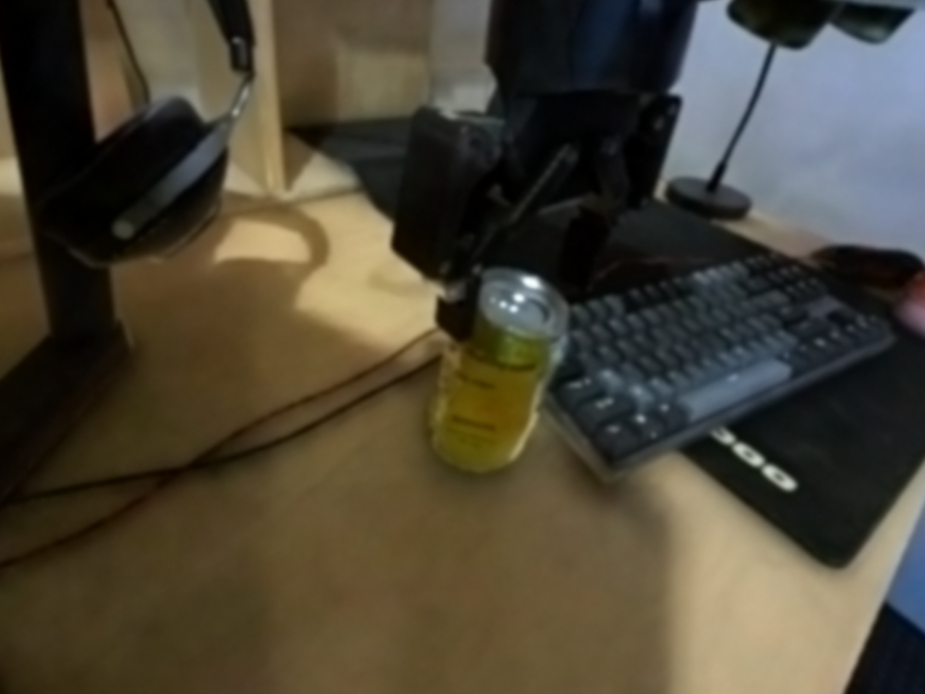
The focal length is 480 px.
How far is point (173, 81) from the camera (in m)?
0.684
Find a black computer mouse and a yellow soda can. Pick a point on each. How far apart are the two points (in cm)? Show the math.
Black computer mouse: at (841, 265), depth ≈ 54.9 cm
Yellow soda can: at (509, 383), depth ≈ 24.5 cm
Difference across the image ≈ 45.1 cm
Depth difference = 54.9 - 24.5 = 30.4 cm
Distance = √(difference across the image² + depth difference²) = √(45.1² + 30.4²) = 54.4 cm
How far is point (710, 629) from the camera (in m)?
0.239
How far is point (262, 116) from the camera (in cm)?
50.5
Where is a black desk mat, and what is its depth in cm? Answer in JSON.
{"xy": [871, 420], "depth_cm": 36.6}
